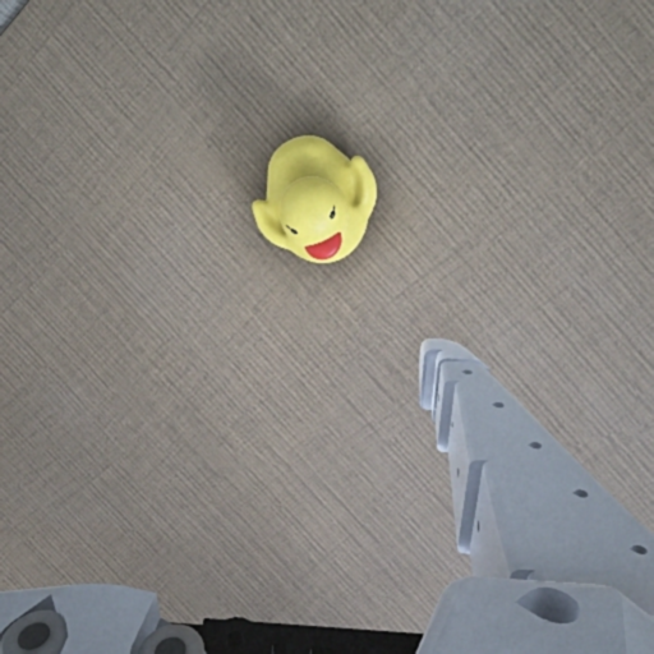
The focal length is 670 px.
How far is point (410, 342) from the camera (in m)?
0.196
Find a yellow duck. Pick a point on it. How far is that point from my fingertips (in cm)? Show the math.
Where the fingertips would meet: pixel (348, 349), depth ≈ 12.4 cm
Yellow duck: pixel (336, 192), depth ≈ 16.8 cm
Ahead = object depth − fingertip depth = 16.8 − 12.4 = 4.4 cm
Right of the fingertips ≈ -0.2 cm
Down from the fingertips ≈ -3.8 cm
Total distance = √(ahead² + right² + down²) = √(4.4² + (-0.2)² + (-3.8)²) = 5.8 cm
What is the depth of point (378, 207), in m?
0.190
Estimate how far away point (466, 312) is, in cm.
19.2
